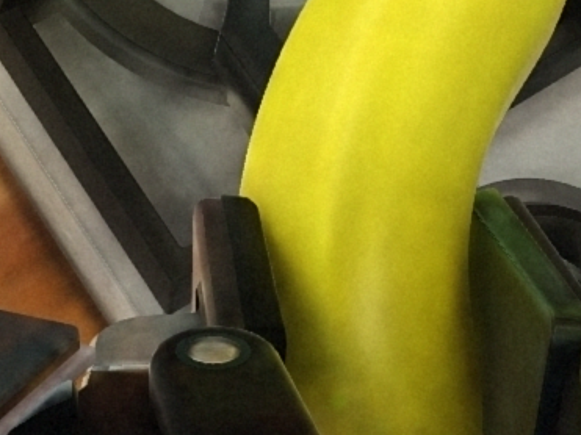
Between the spot at pixel 122,53 and the spot at pixel 287,194, the lens is nearest to the spot at pixel 287,194.
In camera coordinates, the spot at pixel 79,384 has a depth of 27 centimeters.
From the look of it, the yellow banana at 390,135 is 16 centimeters from the camera.
The spot at pixel 79,384 lies at a distance from the yellow banana at 390,135 of about 13 centimeters.
